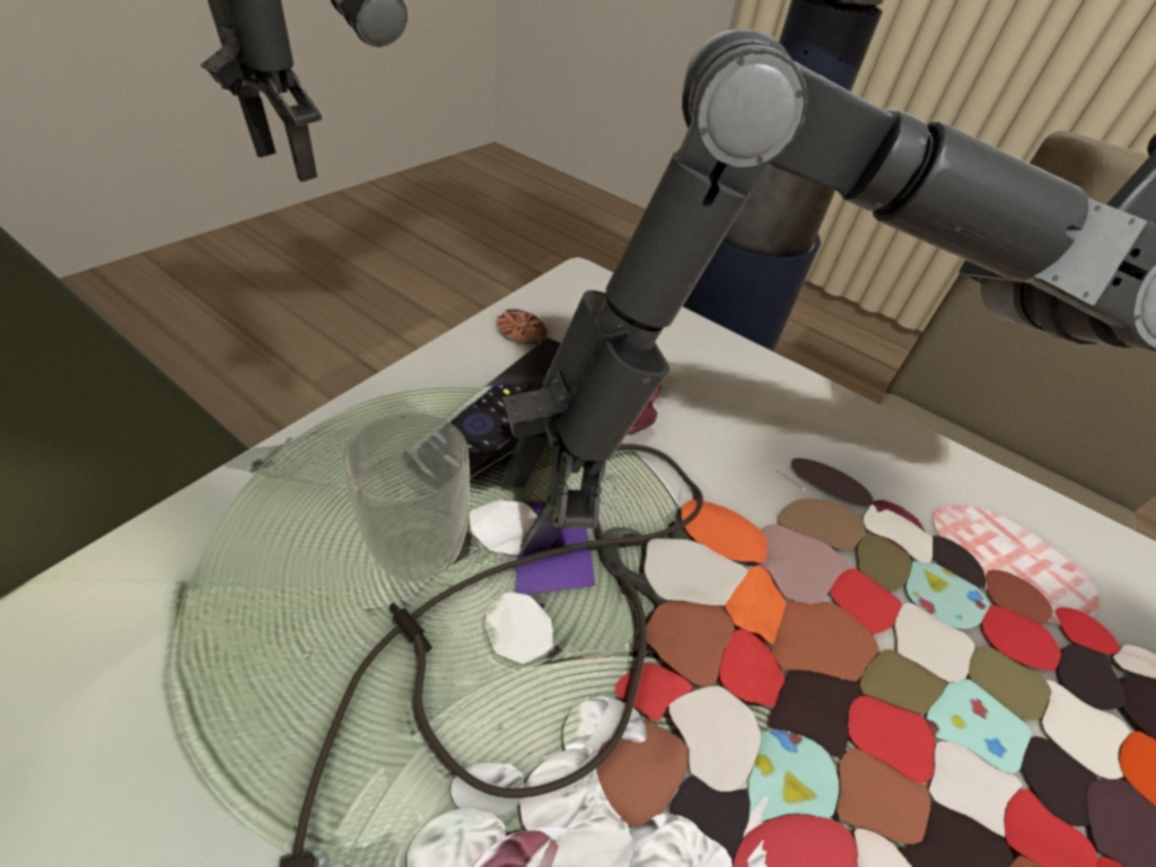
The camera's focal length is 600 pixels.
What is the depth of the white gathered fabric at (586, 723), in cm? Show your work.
Actual size ≈ 3.6 cm
Endpoints: (565, 723), (619, 723)
Size in pixels = 619 - 565 = 54 px
Distance from the camera = focal length * actual size / size in pixels = 600 * 3.6 / 54 = 40.0 cm
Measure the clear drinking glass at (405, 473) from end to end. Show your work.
Actual size ≈ 12.6 cm
Endpoints: (405, 412), (405, 579)
Size in pixels = 579 - 412 = 167 px
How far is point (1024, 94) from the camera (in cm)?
163.9
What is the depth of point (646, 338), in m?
0.38
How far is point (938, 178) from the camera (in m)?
0.34
